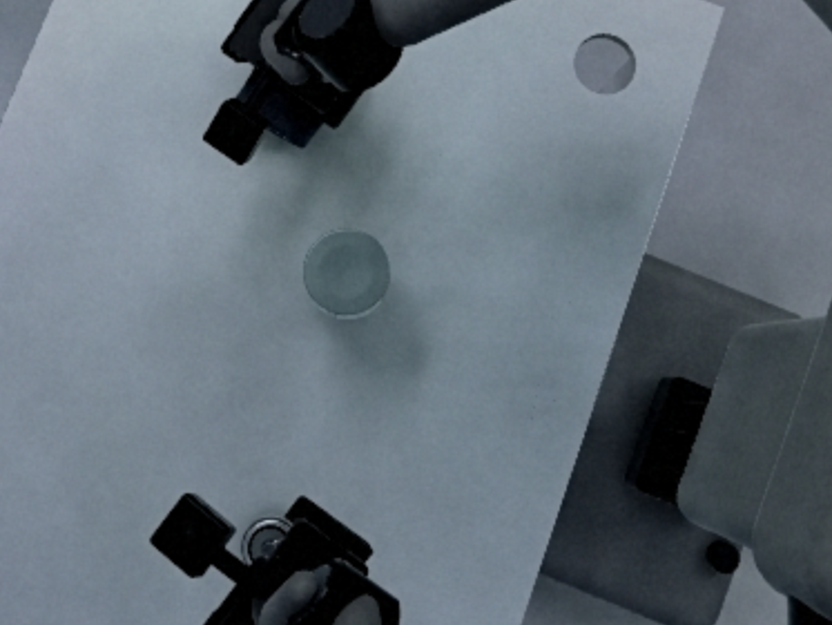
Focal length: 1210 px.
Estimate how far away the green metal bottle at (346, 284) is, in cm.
98.6
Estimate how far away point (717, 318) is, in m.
1.704
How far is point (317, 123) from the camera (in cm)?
110.2
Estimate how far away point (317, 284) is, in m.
0.992
